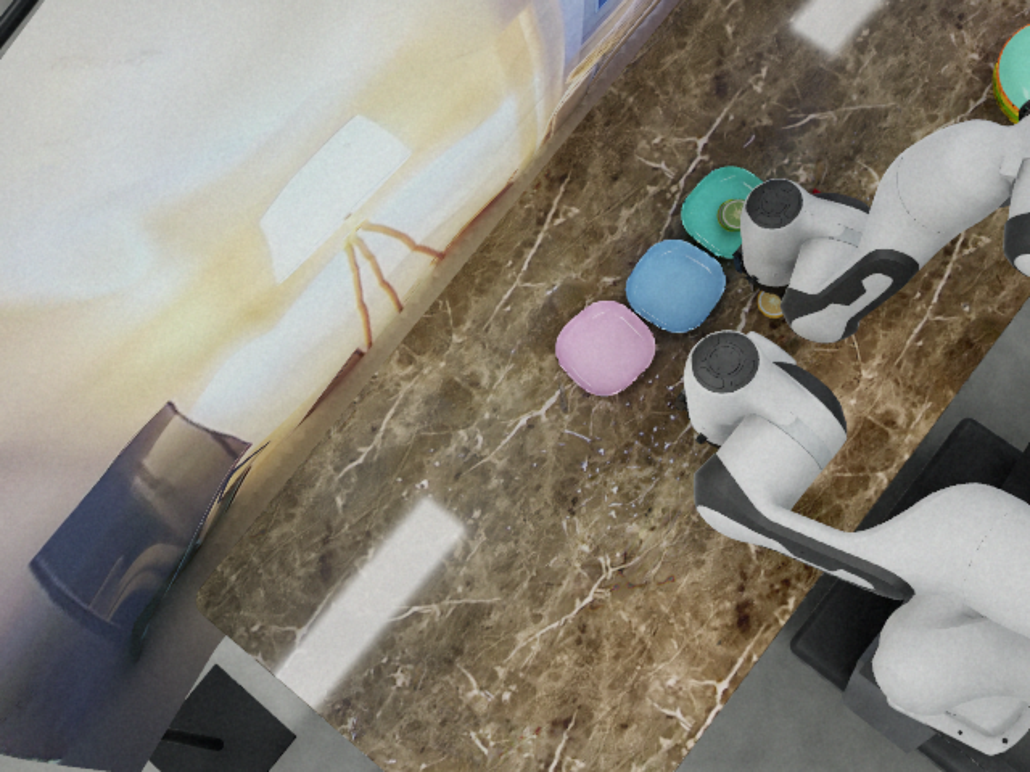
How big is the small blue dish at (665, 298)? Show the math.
Actual size: about 13.2 cm
Endpoints: (639, 261), (712, 310)
Size in the image = sqrt((712 - 639)^2 + (310 - 261)^2) = 88 px
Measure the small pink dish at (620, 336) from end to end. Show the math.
Actual size: about 13.0 cm
Endpoints: (574, 379), (637, 317)
Size in the image = sqrt((637 - 574)^2 + (379 - 317)^2) = 88 px
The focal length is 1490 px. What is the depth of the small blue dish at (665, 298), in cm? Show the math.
Distance = focal length * actual size / size in the image = 1490 * 13.2 / 88 = 223.5 cm
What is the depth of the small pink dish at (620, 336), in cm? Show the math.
Distance = focal length * actual size / size in the image = 1490 * 13.0 / 88 = 220.1 cm
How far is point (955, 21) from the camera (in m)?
2.269
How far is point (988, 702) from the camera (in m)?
1.890
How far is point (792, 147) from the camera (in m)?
2.251
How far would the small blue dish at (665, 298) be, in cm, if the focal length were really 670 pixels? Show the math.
Distance = focal length * actual size / size in the image = 670 * 13.2 / 88 = 100.5 cm
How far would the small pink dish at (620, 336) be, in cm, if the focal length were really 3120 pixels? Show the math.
Distance = focal length * actual size / size in the image = 3120 * 13.0 / 88 = 460.9 cm
